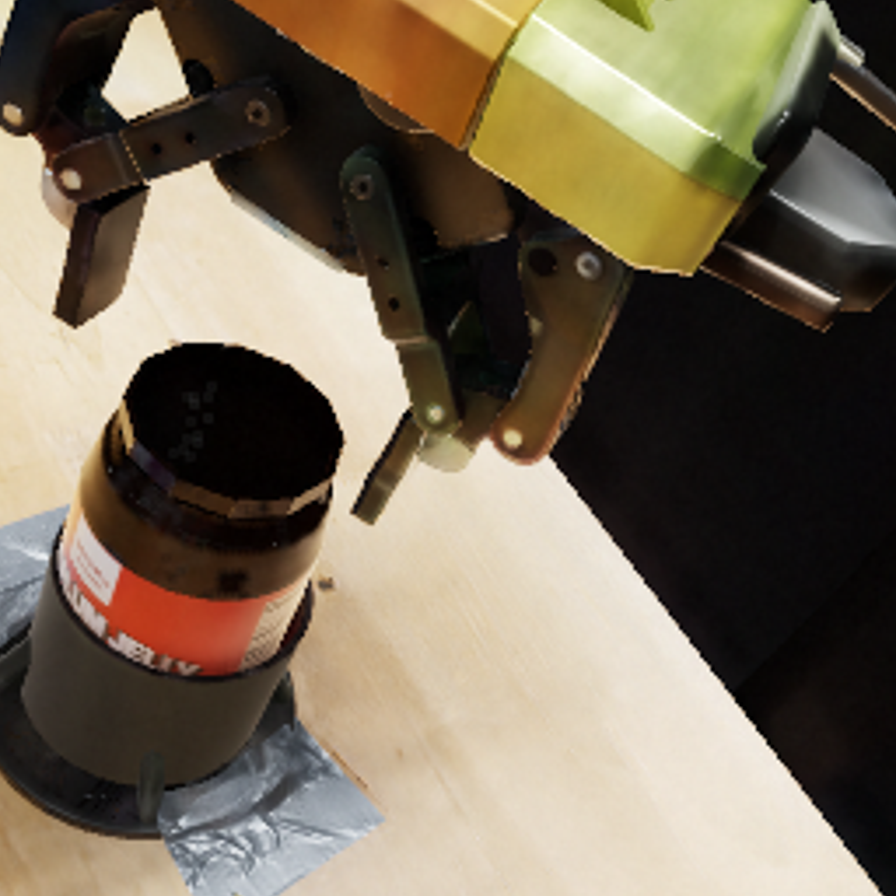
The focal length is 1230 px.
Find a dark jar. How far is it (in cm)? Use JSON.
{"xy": [211, 537], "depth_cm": 31.9}
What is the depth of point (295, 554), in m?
0.336
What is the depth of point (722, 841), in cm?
47.6
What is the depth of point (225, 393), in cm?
34.5
